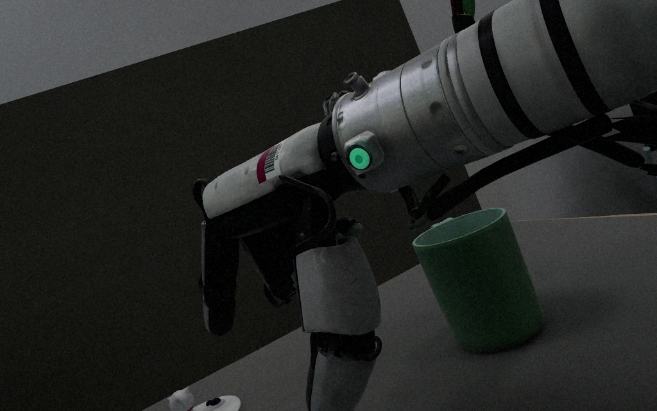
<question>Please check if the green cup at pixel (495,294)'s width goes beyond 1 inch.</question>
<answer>yes</answer>
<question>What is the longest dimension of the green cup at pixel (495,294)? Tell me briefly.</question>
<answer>About 5.0 inches, I think.</answer>
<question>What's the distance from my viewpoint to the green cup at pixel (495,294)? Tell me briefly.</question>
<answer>14.8 inches.</answer>
